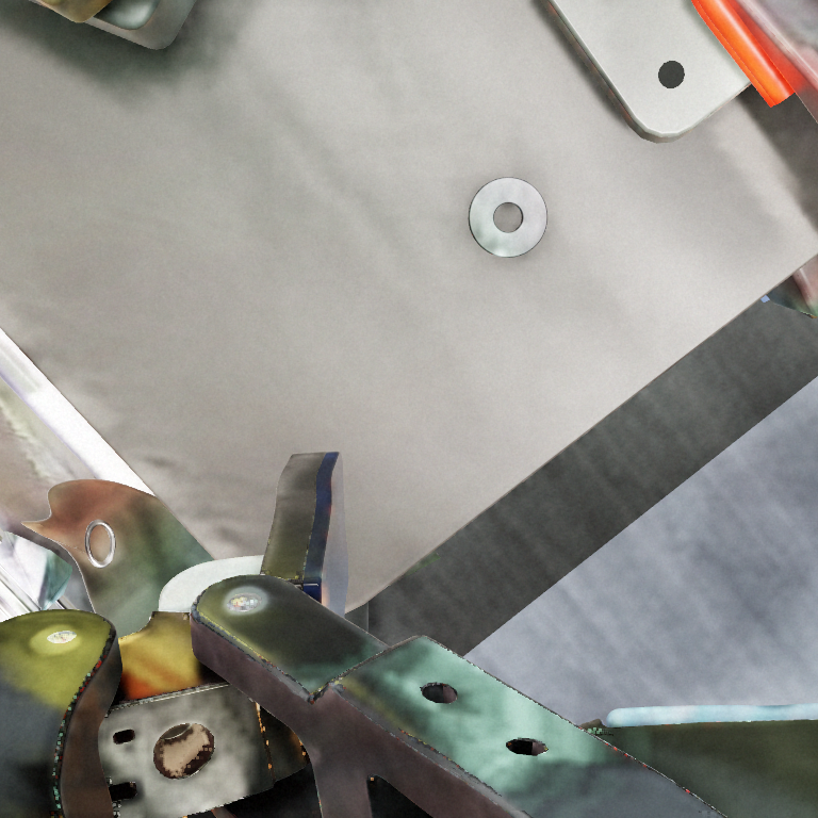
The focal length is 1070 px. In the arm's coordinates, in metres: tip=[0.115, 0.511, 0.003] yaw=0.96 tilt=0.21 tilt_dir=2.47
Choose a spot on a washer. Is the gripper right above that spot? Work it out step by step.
Washer: at (490, 190)
Where the gripper would land: (526, 370)
Error right in the image ≈ -0.010 m
Error up in the image ≈ 0.044 m
Image right, in the arm's axes = (cos(yaw), sin(yaw)) = (cos(0.96), sin(0.96)) = (0.574, 0.819)
Image up, in the arm's axes = (-sin(yaw), cos(yaw)) = (-0.819, 0.574)
Move = error right · image right + error up · image up = -0.010 · (0.574, 0.819) + 0.044 · (-0.819, 0.574) = (-0.042, 0.017) m
New position = tip + move = (0.115, 0.511) + (-0.042, 0.017) = (0.073, 0.528) m
Length of the move = √((-0.042)² + 0.017²) = 0.045 m
Lined up (within 0.02 m)? 0.045 ≥ 0.02, so no
